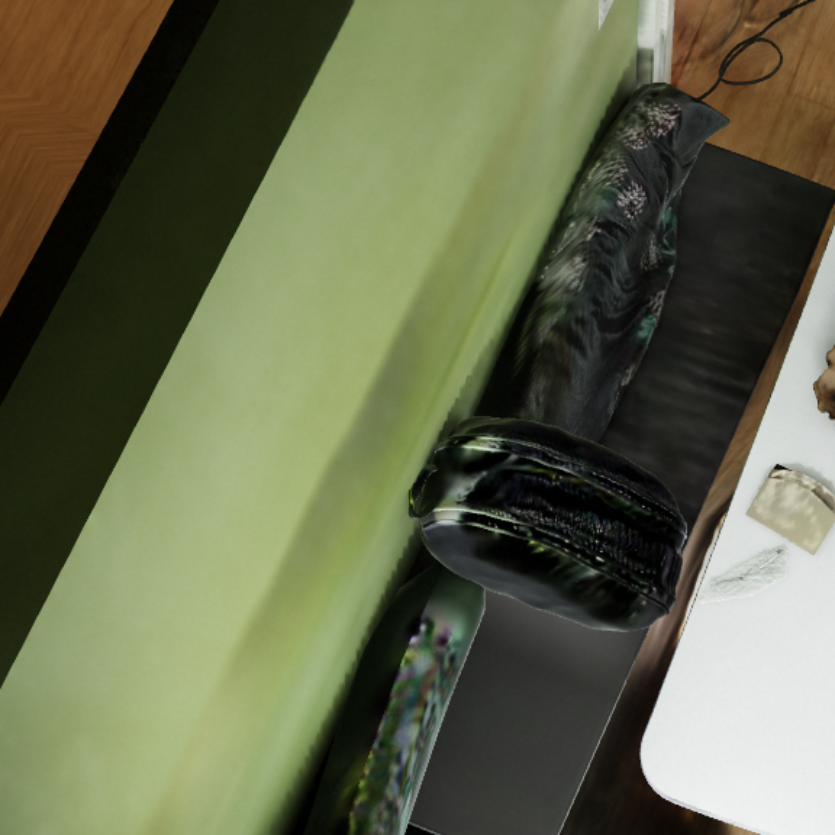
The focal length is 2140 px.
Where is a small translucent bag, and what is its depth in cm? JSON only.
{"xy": [721, 589], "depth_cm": 427.4}
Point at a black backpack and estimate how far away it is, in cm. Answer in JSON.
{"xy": [599, 524], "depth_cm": 424.3}
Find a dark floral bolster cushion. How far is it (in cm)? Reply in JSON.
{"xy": [621, 200], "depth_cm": 454.9}
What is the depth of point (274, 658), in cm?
360.3
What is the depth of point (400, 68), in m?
2.976
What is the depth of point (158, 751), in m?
3.115
